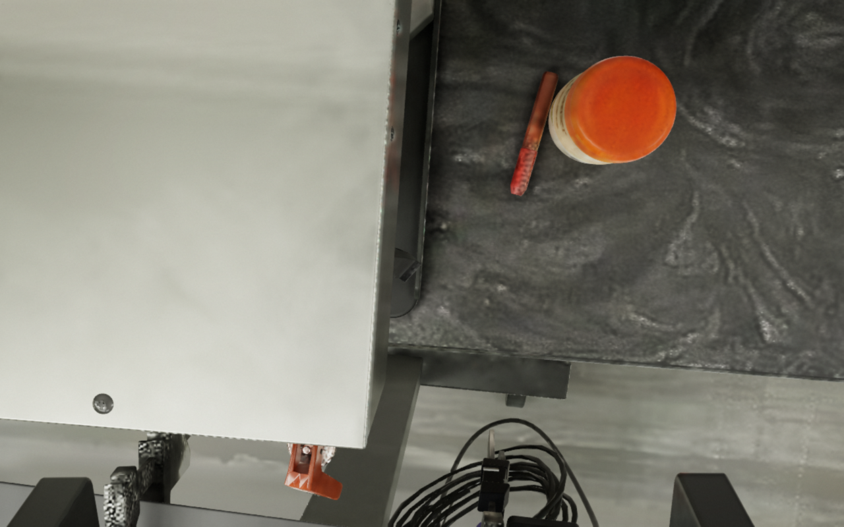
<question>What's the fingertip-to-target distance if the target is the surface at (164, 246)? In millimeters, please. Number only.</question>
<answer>233</answer>
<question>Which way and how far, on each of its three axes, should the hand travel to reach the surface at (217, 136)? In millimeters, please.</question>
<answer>left 75, up 15 and forward 218</answer>
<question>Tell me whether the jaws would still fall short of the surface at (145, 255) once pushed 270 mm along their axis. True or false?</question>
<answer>False</answer>
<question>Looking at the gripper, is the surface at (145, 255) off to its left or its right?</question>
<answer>left</answer>
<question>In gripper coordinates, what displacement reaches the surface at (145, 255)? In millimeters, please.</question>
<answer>left 105, down 31 and forward 209</answer>
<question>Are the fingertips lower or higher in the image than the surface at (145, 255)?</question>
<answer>Lower</answer>
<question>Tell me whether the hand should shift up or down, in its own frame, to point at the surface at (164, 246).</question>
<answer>down</answer>
